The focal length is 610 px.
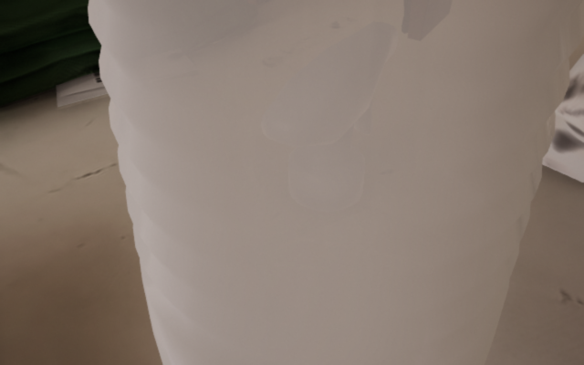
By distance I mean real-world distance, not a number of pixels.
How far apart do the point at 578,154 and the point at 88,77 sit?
0.244 meters

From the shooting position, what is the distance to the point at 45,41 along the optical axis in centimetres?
31.2

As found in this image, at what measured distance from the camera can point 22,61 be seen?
310 millimetres

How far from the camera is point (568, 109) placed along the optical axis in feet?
0.802

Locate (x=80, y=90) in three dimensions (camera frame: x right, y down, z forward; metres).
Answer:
(-0.109, -0.047, 0.317)

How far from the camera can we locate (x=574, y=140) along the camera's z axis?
248mm

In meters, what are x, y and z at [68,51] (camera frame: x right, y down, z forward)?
(-0.116, -0.068, 0.320)

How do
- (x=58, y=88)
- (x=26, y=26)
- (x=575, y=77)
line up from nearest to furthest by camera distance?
(x=575, y=77)
(x=26, y=26)
(x=58, y=88)

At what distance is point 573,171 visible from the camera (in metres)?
0.257

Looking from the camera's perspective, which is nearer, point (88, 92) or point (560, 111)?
point (560, 111)

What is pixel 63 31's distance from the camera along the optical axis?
1.042 feet

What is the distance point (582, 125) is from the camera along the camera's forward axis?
242 mm

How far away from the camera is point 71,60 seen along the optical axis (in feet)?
1.054

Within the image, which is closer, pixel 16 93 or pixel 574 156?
pixel 574 156

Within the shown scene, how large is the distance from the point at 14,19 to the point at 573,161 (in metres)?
0.263

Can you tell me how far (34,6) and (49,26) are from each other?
1.2 centimetres

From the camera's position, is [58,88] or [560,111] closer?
[560,111]

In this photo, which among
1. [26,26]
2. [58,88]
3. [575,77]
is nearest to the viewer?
[575,77]

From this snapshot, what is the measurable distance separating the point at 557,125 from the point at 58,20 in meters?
0.239

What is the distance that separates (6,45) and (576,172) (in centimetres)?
26.9

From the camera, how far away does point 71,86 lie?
321mm

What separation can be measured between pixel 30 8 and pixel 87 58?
1.50 inches

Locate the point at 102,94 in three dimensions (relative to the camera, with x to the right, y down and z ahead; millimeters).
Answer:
(-97, -45, 315)
